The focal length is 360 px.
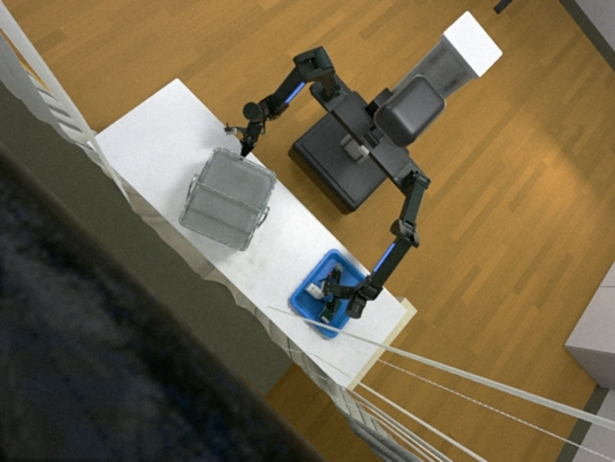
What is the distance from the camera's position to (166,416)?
64.0 cm

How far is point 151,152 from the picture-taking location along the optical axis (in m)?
1.411

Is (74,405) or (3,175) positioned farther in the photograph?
(3,175)

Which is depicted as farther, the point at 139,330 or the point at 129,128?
the point at 129,128

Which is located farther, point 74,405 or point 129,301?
point 129,301

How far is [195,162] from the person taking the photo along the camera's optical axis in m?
1.454

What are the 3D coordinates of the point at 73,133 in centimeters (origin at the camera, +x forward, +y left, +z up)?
(155.4, 100.9, 41.9)

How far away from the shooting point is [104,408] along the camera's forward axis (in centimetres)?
48.5

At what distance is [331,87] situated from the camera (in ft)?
4.515

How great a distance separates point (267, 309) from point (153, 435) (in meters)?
0.920

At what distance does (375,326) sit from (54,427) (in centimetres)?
134.4

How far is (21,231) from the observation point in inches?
33.38

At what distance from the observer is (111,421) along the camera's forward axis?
1.553 feet

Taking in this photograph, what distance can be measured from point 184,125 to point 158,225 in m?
0.483

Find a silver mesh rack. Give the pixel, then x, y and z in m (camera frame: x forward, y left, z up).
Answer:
[217,202], at (1.317, 0.329, 0.104)

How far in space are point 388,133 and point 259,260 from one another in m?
0.703

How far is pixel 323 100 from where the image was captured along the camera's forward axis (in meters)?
1.525

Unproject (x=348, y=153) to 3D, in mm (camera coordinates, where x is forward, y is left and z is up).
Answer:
(2125, -243, 455)
